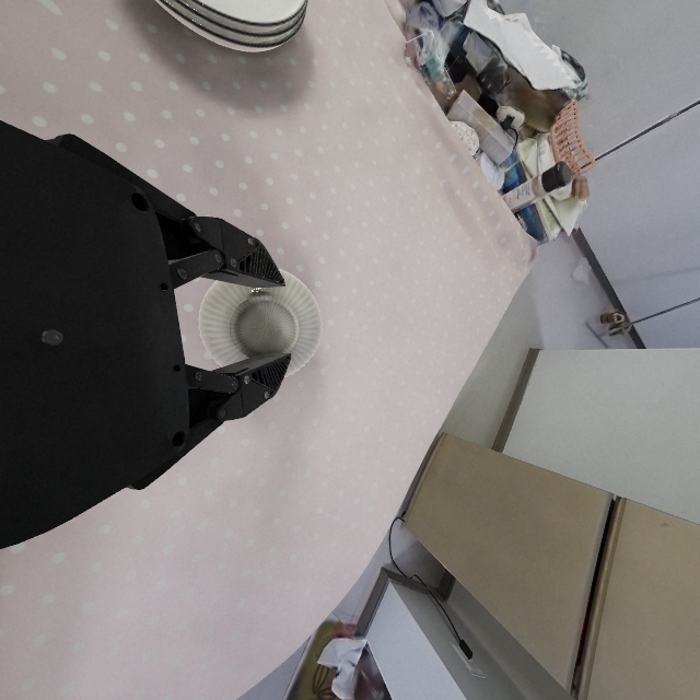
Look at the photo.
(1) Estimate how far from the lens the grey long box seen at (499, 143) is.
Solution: I'd estimate 42.0 centimeters.
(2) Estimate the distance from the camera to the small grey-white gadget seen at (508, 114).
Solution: About 40.9 centimeters from the camera.
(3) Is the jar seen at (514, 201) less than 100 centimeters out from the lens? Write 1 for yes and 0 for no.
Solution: 1
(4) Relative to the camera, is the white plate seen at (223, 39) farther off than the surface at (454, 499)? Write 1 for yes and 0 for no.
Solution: 0
